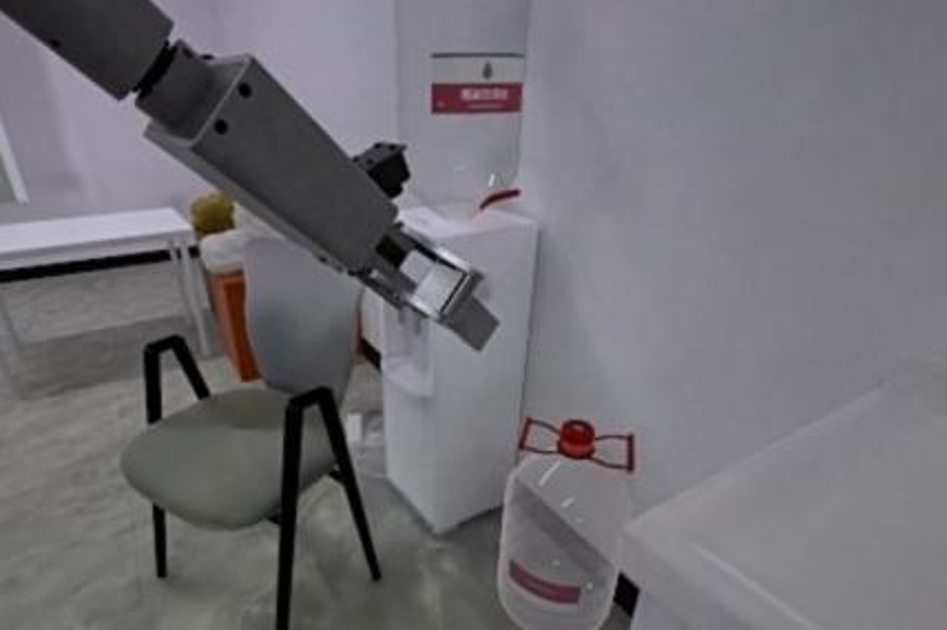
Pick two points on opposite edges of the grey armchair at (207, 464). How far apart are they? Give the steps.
True size ≈ 46.9 cm
Edges: (121, 468), (351, 458)
Size in the image = √((351 - 121)² + (468 - 458)²) = 230 px
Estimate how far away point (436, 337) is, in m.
1.233
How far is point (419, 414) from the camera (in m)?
1.410
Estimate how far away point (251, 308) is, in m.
1.322
